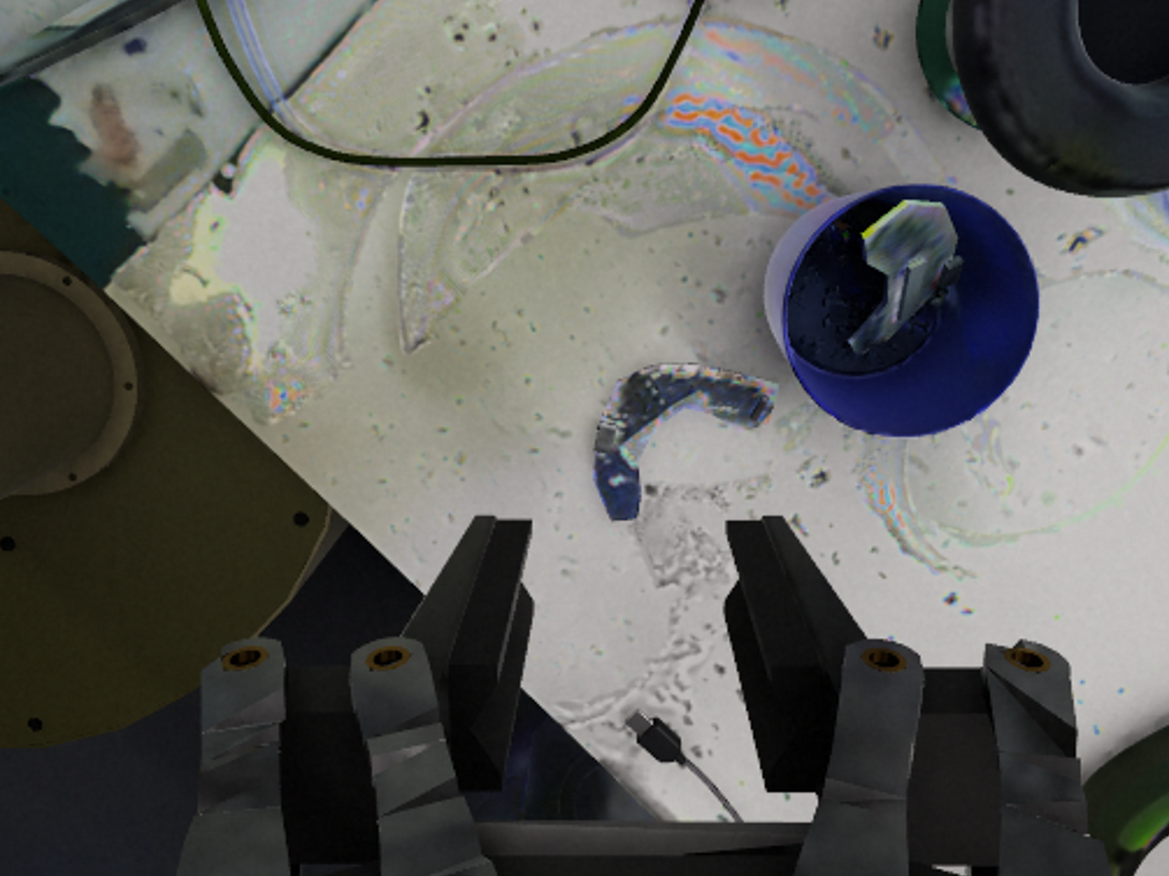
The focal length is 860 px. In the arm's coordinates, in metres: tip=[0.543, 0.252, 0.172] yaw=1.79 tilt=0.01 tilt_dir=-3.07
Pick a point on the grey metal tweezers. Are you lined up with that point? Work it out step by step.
Grey metal tweezers: at (22, 63)
Where the gripper would land: (624, 438)
Gap right in the image ≈ -0.169 m
Gap up in the image ≈ 0.114 m
Image right, in the arm's axes = (cos(yaw), sin(yaw)) = (cos(1.79), sin(1.79)) = (-0.217, 0.976)
Image up, in the arm's axes = (-sin(yaw), cos(yaw)) = (-0.976, -0.217)
Move = gap right × image right + gap up × image up = -0.169 × (-0.217, 0.976) + 0.114 × (-0.976, -0.217) = (-0.075, -0.190) m
Goal = tip + move = (0.543, 0.252) + (-0.075, -0.190) = (0.468, 0.062) m
Distance to move = √((-0.075)² + (-0.190)²) = 0.204 m
Lined up (within 0.02 m)? 0.204 ≥ 0.02, so no
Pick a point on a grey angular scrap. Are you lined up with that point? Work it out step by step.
Grey angular scrap: at (914, 275)
Where the gripper would land: (624, 438)
Gap right in the image ≈ 0.078 m
Gap up in the image ≈ 0.055 m
Image right, in the arm's axes = (cos(yaw), sin(yaw)) = (cos(1.79), sin(1.79)) = (-0.217, 0.976)
Image up, in the arm's axes = (-sin(yaw), cos(yaw)) = (-0.976, -0.217)
Move = gap right × image right + gap up × image up = 0.078 × (-0.217, 0.976) + 0.055 × (-0.976, -0.217) = (-0.071, 0.064) m
Goal = tip + move = (0.543, 0.252) + (-0.071, 0.064) = (0.472, 0.316) m
Distance to move = √((-0.071)² + 0.064²) = 0.096 m
Lined up (within 0.02 m)? 0.096 ≥ 0.02, so no
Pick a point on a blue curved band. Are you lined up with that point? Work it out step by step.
Blue curved band: at (656, 405)
Where the gripper would land: (624, 438)
Gap right in the image ≈ 0.010 m
Gap up in the image ≈ 0.011 m
Image right, in the arm's axes = (cos(yaw), sin(yaw)) = (cos(1.79), sin(1.79)) = (-0.217, 0.976)
Image up, in the arm's axes = (-sin(yaw), cos(yaw)) = (-0.976, -0.217)
Move = gap right × image right + gap up × image up = 0.010 × (-0.217, 0.976) + 0.011 × (-0.976, -0.217) = (-0.013, 0.007) m
Goal = tip + move = (0.543, 0.252) + (-0.013, 0.007) = (0.530, 0.259) m
Distance to move = √((-0.013)² + 0.007²) = 0.015 m
Lined up (within 0.02 m)? 0.015 < 0.02, so yes
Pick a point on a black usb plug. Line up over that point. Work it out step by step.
Black usb plug: at (651, 742)
Where the gripper would land: (624, 438)
Gap right in the image ≈ 0.009 m
Gap up in the image ≈ -0.103 m
Image right, in the arm's axes = (cos(yaw), sin(yaw)) = (cos(1.79), sin(1.79)) = (-0.217, 0.976)
Image up, in the arm's axes = (-sin(yaw), cos(yaw)) = (-0.976, -0.217)
Move = gap right × image right + gap up × image up = 0.009 × (-0.217, 0.976) + (-0.103) × (-0.976, -0.217) = (0.099, 0.031) m
Goal = tip + move = (0.543, 0.252) + (0.099, 0.031) = (0.642, 0.283) m
Distance to move = √(0.099² + 0.031²) = 0.104 m
Already lined up (within 0.02 m)? 0.104 ≥ 0.02, so no
